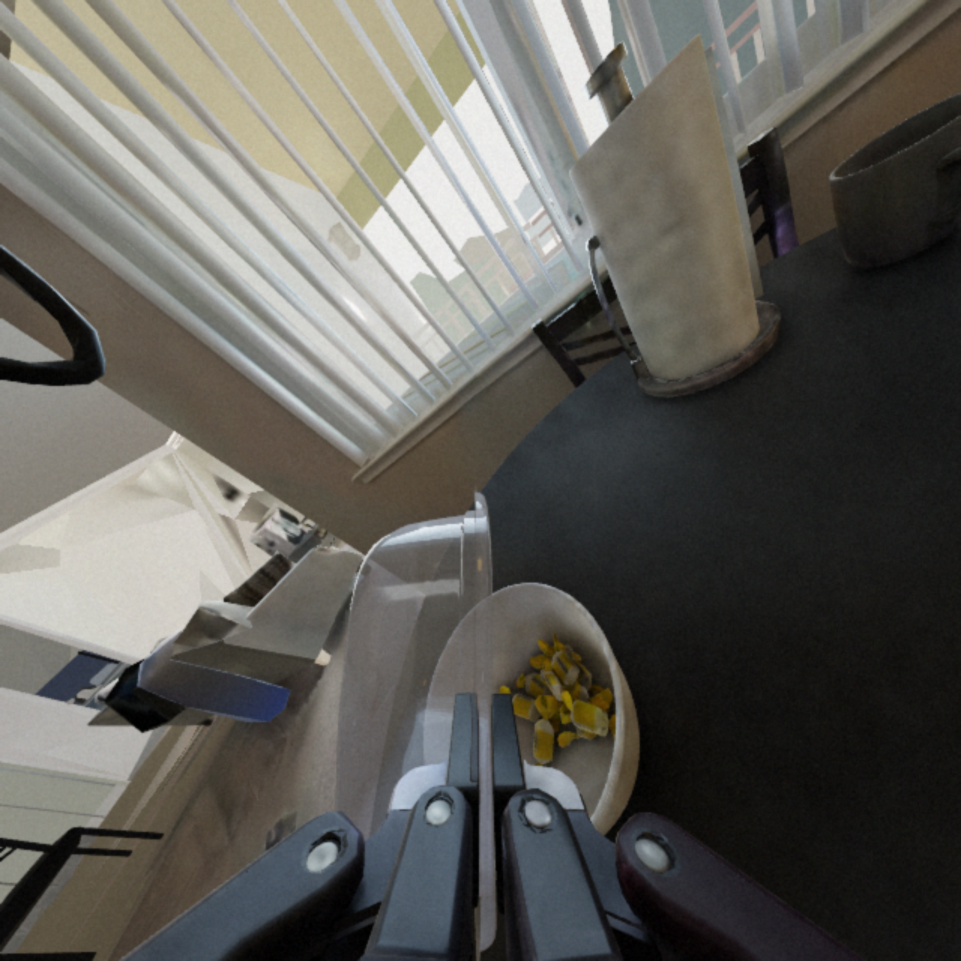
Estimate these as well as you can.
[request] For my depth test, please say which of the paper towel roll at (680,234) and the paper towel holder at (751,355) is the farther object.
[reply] The paper towel holder.
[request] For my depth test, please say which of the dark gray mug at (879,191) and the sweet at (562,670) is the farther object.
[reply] The dark gray mug.
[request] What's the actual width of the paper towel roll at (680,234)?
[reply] 19.1cm.
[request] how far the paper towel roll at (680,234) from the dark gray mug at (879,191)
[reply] 19.5cm.
